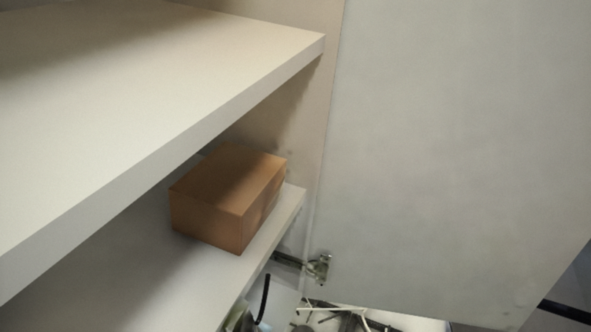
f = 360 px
1. How wide is the brown box, for grasping purposes (millimetres)?
Approximately 112 mm.
2. i need the depth for the grate at x=342, y=313
I need it in millimetres.
Approximately 1100 mm.
3. How far back from the lens is the white rod (millimetres)?
Approximately 1102 mm.
4. How far does the camera sit from the brown box (millimetres)?
Approximately 368 mm.
